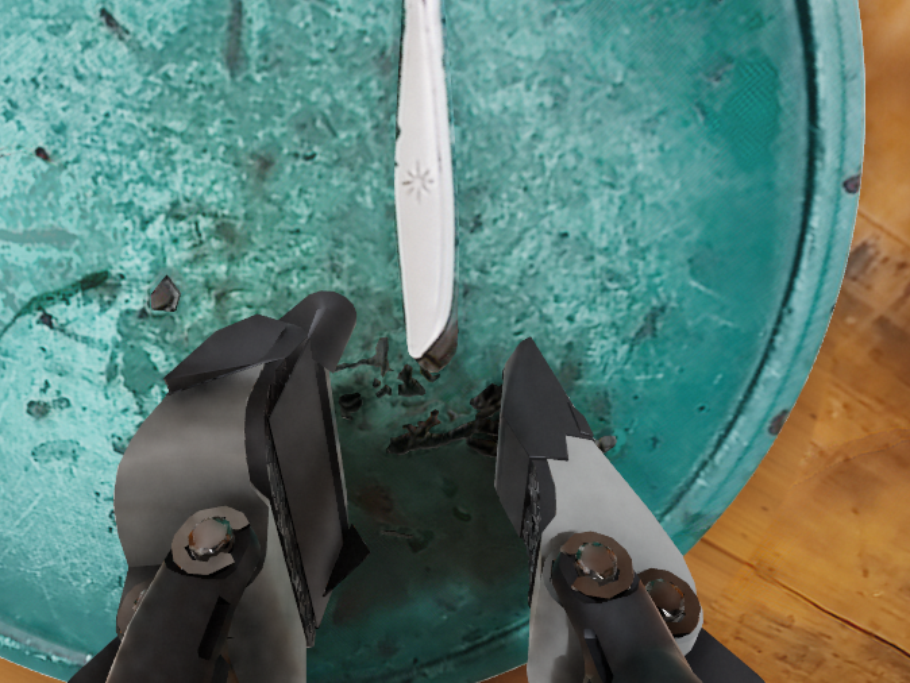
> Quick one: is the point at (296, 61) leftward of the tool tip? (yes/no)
Yes.
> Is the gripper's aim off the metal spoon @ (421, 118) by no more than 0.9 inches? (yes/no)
No.
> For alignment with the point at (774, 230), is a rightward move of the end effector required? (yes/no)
Yes.
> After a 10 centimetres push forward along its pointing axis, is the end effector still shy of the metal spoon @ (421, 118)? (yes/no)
No.
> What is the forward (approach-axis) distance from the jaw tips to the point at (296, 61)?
5 centimetres along the approach axis.
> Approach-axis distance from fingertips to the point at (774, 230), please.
That'd be 4 centimetres.
